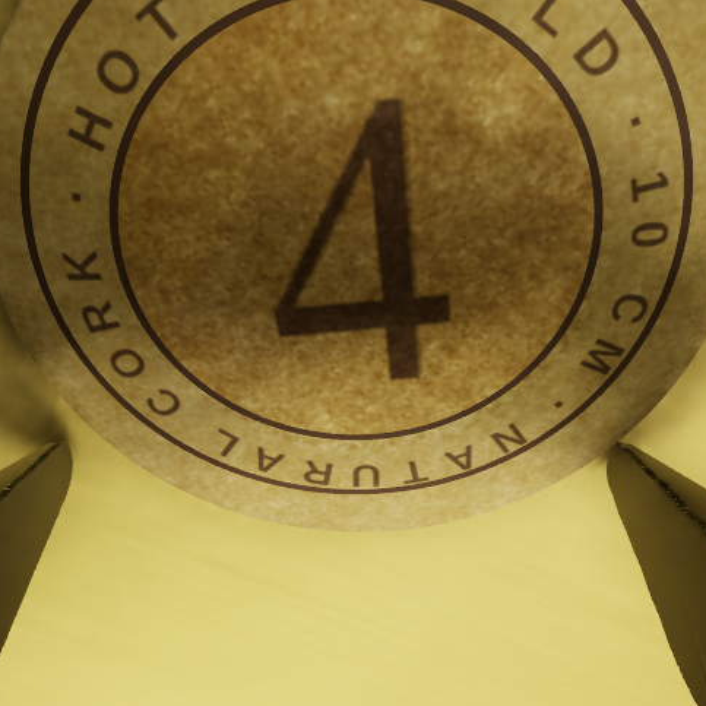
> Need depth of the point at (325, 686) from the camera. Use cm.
~15.9 centimetres
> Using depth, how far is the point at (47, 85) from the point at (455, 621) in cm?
~11.5 centimetres
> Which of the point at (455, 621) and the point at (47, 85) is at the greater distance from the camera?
the point at (455, 621)
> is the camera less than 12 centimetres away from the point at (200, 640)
no
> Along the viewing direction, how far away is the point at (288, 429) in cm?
~11.8 centimetres
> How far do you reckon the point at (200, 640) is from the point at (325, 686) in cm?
~2.8 centimetres
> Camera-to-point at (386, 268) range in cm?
~10.3 centimetres
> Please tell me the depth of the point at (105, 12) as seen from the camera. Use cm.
~8.7 centimetres
